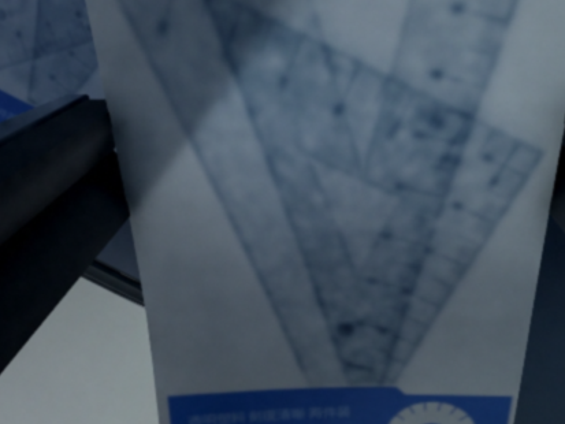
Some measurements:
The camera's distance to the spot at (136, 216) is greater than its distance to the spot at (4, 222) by 0.03 m.
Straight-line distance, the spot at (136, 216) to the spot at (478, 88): 0.06 m.
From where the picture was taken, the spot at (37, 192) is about 0.08 m away.
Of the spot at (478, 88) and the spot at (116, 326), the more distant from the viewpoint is the spot at (116, 326).
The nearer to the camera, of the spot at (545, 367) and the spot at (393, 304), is the spot at (393, 304).
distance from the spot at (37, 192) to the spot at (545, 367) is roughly 0.19 m
